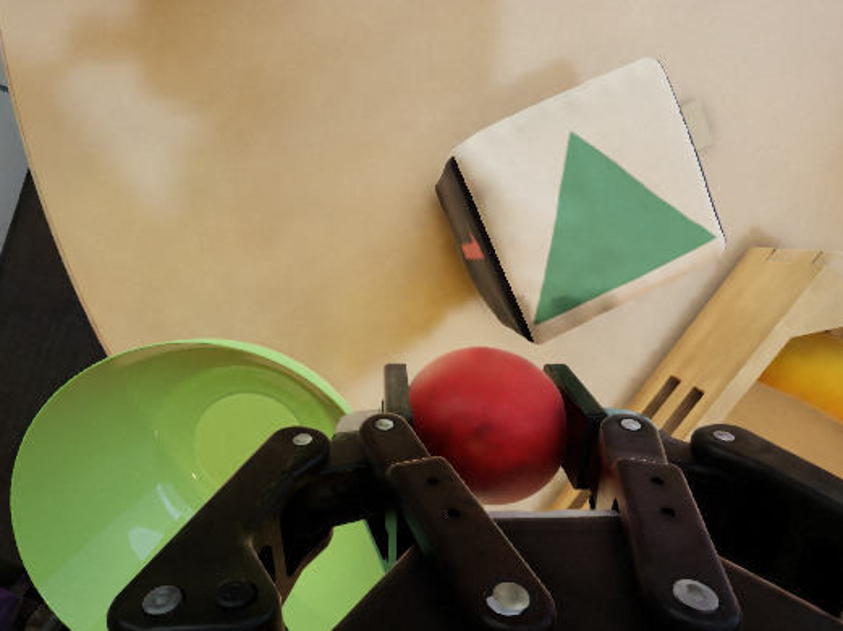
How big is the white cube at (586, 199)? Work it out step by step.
Actual span ~ 13.4 cm
Endpoints: (462, 260), (711, 140)
Span in the image = sqrt((711 - 462)**2 + (260 - 140)**2) = 276 px
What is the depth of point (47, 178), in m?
0.266
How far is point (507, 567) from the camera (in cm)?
7.8
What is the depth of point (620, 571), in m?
0.086
